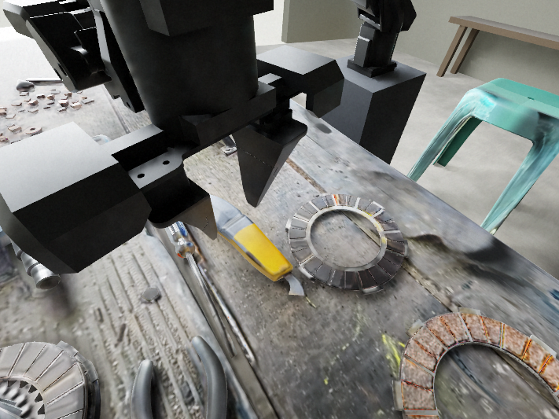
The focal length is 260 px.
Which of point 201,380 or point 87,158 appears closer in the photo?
point 87,158

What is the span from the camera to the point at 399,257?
19.9 cm

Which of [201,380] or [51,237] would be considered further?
[201,380]

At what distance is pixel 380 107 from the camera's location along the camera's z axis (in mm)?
438

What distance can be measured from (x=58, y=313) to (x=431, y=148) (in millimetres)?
1153

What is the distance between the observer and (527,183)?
0.797 m

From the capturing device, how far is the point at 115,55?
11.6 centimetres

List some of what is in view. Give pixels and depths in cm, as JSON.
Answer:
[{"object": "utility knife", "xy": [241, 236], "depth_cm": 20.2}, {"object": "screwdriver", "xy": [183, 250], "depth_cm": 19.7}, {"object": "green plastic seat", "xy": [538, 112], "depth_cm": 74.0}, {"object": "pliers", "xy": [212, 378], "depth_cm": 14.1}, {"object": "grey clutch plate", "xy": [379, 274], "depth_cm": 19.0}]

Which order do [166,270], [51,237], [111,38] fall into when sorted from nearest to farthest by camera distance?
[51,237] → [111,38] → [166,270]

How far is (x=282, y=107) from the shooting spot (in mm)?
168

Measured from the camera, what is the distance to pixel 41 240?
0.083 m

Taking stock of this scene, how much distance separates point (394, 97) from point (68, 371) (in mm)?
520

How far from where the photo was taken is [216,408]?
13.2 cm

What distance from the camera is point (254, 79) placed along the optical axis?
0.119 metres

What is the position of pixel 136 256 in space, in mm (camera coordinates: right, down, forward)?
(-110, 37, 200)

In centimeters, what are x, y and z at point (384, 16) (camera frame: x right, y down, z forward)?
(15.3, -27.9, 36.8)

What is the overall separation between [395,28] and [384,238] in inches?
13.80

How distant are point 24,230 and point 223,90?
0.084 metres
